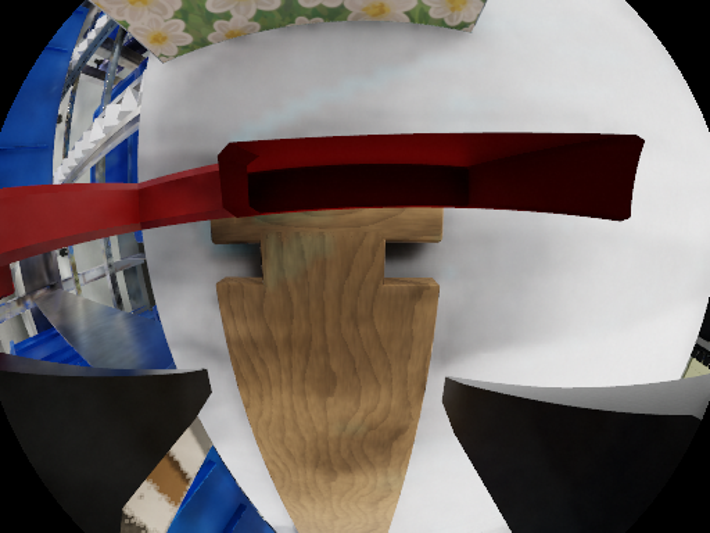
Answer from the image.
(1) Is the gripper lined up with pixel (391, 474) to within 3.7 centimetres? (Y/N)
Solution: N.
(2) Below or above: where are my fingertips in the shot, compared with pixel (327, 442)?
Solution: Above.
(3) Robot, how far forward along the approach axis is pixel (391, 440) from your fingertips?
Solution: ~0.9 centimetres.
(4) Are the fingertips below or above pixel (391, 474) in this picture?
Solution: Above.
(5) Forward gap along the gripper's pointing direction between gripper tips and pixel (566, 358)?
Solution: ~1.3 centimetres.
